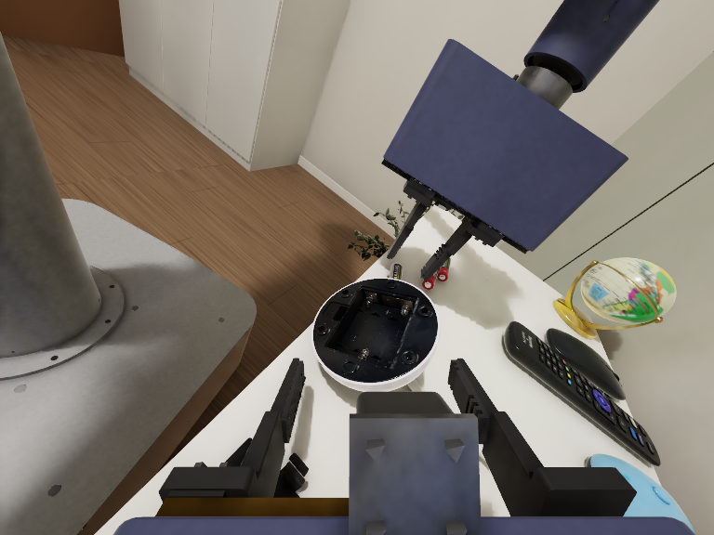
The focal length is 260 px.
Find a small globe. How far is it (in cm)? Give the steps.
Pixel: (614, 293)
Edge pixels: (605, 261), (622, 328)
Apparent size = √((622 - 605)² + (328 - 261)²) = 69 px
Physical size ≈ 10.6 cm
Distance = focal length × physical size / apparent size = 260 × 10.6 / 69 = 39.9 cm
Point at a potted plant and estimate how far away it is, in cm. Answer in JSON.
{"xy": [384, 248], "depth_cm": 76.6}
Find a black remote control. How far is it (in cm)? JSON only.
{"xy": [546, 361], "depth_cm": 27.7}
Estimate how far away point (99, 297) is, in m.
0.509
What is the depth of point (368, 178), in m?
1.830
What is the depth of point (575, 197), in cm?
18.8
